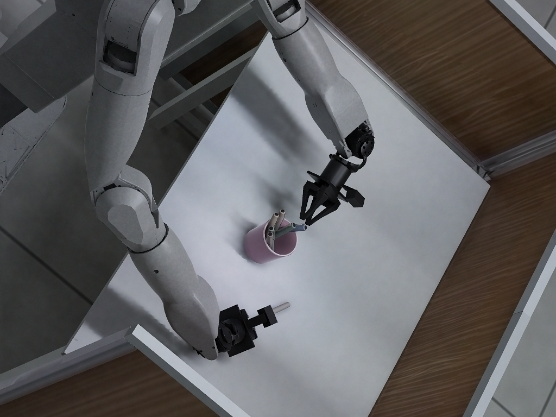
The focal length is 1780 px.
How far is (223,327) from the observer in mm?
3819

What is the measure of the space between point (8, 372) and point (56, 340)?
0.425 metres

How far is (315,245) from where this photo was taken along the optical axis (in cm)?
419.7

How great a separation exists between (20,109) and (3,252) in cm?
62.3

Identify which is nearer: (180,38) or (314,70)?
(180,38)

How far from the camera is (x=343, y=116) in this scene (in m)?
4.004

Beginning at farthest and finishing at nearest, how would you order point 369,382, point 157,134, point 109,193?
point 157,134
point 369,382
point 109,193

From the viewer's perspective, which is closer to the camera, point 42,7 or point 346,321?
point 42,7

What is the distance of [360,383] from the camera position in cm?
416.6

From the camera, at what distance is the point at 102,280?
4.718m

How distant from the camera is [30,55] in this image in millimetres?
3823

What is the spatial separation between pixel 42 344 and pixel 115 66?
4.667ft

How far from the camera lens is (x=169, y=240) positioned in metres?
3.618

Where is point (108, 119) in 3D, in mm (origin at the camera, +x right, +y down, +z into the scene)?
(-323, -170, 3384)

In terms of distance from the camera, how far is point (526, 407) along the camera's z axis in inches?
211.80

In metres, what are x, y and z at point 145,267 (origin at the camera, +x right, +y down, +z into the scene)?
(-0.271, 0.121, 3.627)

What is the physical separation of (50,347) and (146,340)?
1.270 m
